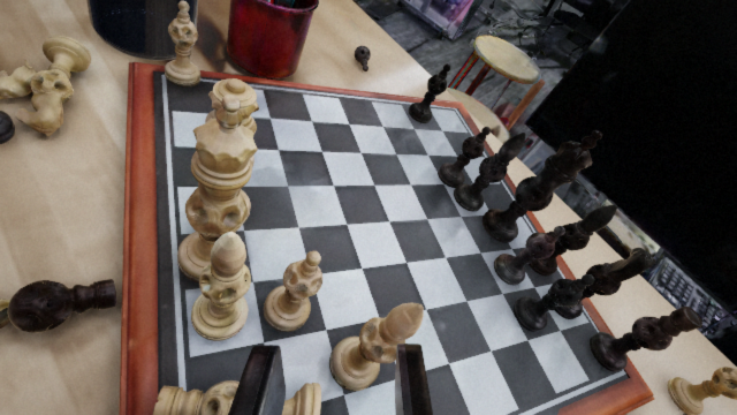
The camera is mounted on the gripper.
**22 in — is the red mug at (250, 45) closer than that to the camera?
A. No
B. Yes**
B. Yes

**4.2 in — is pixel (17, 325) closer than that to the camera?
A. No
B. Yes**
A. No

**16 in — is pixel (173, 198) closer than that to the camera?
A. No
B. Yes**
B. Yes

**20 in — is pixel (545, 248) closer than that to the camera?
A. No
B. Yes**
B. Yes

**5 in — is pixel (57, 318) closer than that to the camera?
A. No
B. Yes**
A. No

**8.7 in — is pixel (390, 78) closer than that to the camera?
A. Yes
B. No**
B. No

